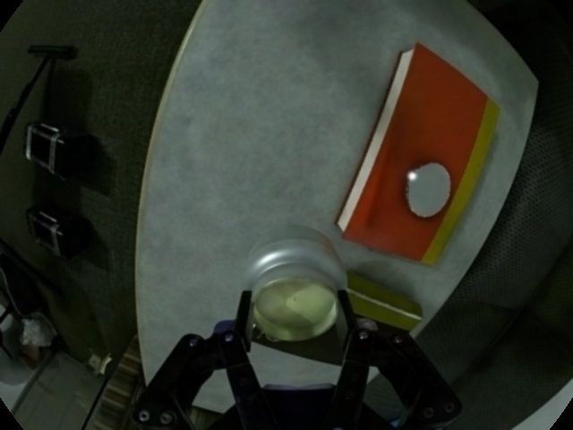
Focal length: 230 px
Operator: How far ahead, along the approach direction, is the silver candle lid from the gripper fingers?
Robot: 93 mm
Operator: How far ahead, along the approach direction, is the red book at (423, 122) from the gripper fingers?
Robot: 105 mm
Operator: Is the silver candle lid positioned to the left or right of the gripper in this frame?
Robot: right
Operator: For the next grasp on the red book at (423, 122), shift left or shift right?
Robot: right
